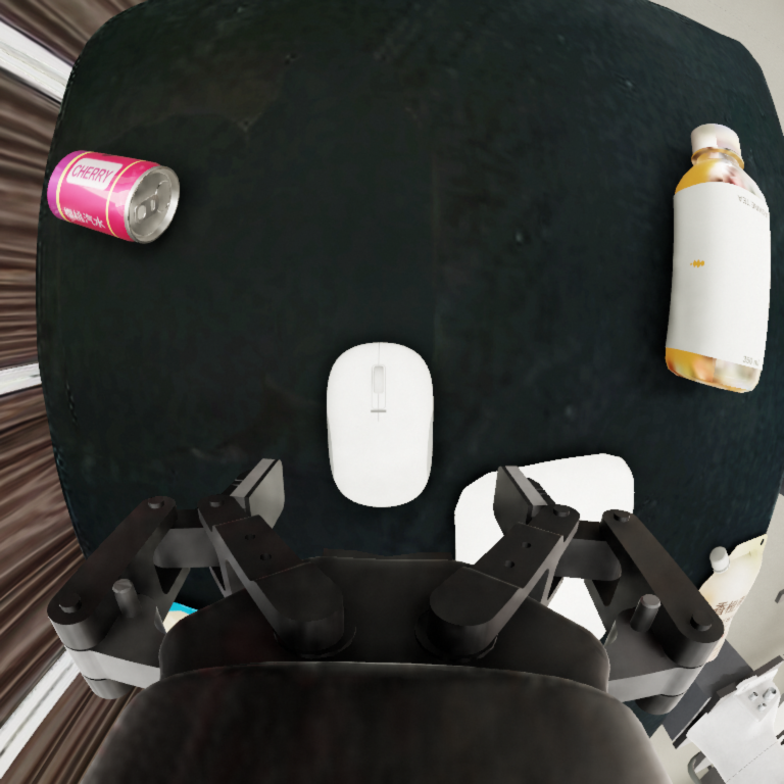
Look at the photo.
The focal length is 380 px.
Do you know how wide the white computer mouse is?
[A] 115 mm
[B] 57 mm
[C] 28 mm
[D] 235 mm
B
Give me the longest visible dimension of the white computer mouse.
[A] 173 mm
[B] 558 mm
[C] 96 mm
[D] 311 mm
C
